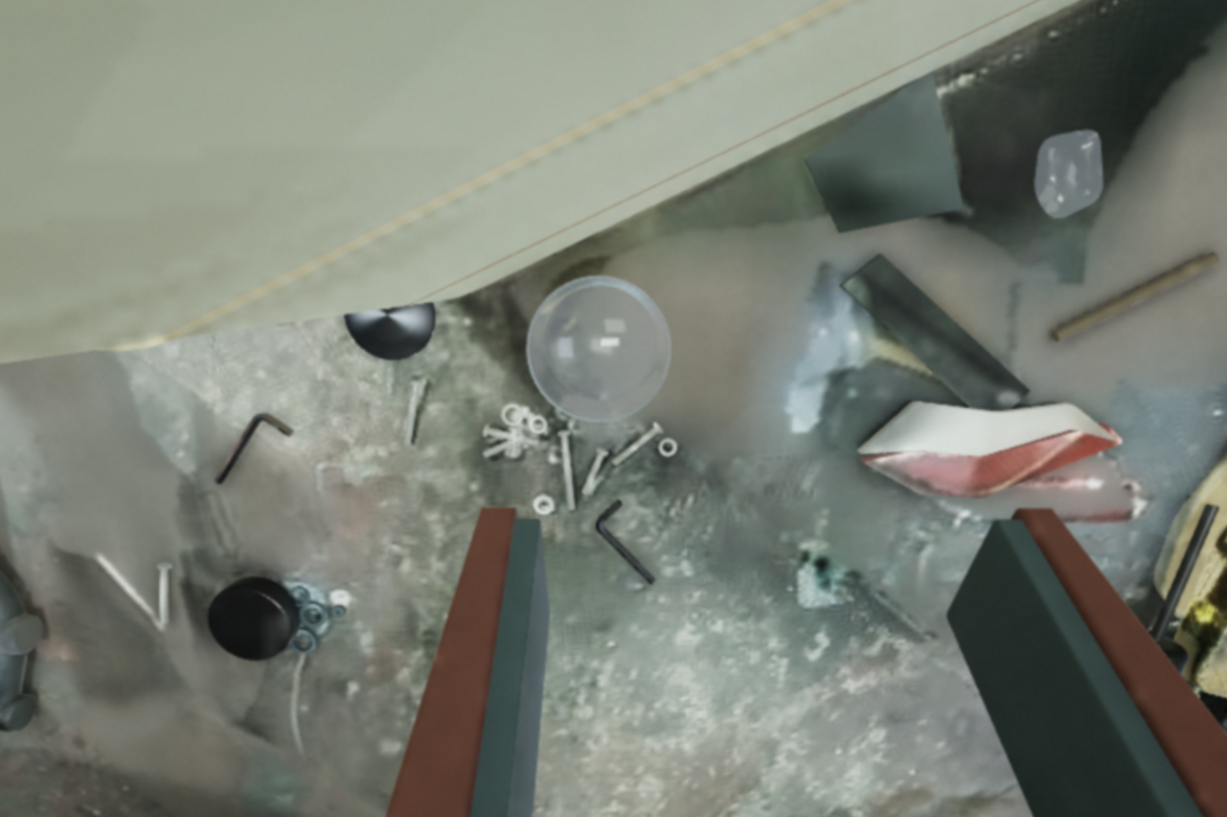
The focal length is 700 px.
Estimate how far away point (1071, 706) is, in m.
0.07
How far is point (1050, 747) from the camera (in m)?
0.07
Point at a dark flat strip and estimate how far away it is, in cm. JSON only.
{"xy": [955, 344], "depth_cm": 36.4}
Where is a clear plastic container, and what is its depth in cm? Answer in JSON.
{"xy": [603, 340], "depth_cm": 36.6}
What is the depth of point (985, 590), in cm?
8.7
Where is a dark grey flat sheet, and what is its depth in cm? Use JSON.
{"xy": [917, 172], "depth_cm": 34.3}
